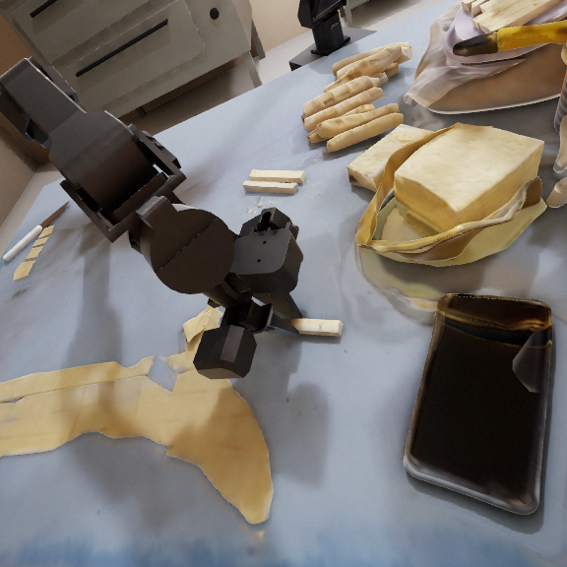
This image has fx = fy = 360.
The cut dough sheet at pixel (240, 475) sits 13.4 inches from the camera.
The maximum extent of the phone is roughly 6.7 inches.
